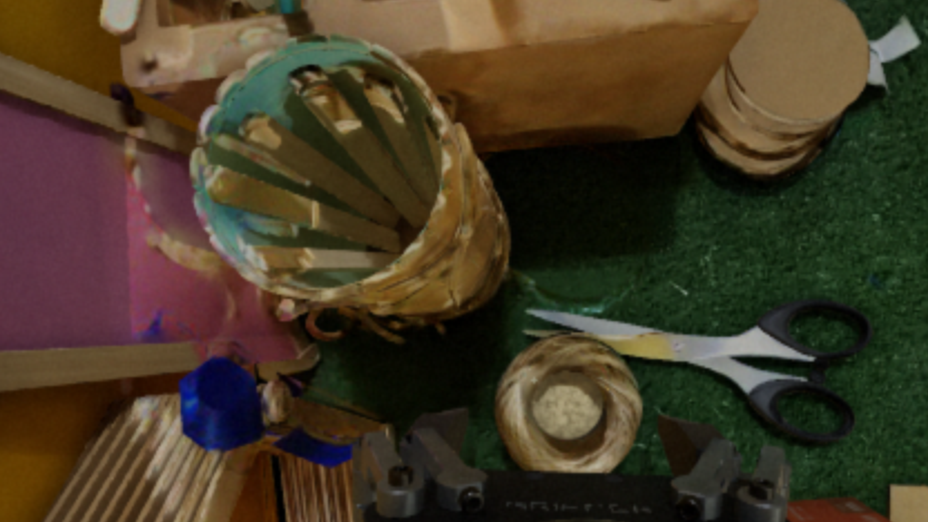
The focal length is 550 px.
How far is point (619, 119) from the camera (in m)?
0.235
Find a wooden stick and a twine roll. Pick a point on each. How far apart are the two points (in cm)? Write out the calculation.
Wooden stick: at (248, 199), depth ≈ 15.5 cm
Twine roll: at (554, 378), depth ≈ 25.3 cm
Offset across the image ≈ 10.7 cm
Depth offset = 25.3 - 15.5 = 9.8 cm
Total distance = √(offset across the image² + depth offset²) = √(10.7² + 9.8²) = 14.5 cm
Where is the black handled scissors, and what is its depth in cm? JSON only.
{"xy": [757, 337], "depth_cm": 25.5}
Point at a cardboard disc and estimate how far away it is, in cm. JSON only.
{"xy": [717, 103], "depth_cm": 24.0}
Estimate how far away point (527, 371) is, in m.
0.235
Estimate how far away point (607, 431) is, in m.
0.231
